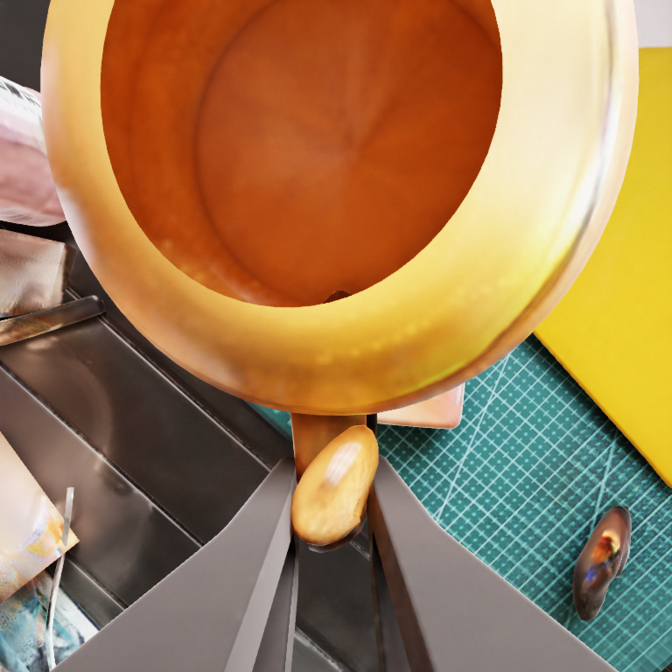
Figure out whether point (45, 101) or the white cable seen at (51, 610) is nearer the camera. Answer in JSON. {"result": "point (45, 101)"}
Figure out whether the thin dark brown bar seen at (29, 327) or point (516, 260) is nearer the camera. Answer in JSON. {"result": "point (516, 260)"}
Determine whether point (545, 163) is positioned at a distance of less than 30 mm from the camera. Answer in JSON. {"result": false}
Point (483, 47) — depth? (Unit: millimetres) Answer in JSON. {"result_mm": 129}
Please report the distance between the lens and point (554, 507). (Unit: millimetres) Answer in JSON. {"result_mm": 287}
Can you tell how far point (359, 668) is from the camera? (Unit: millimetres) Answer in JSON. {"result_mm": 307}
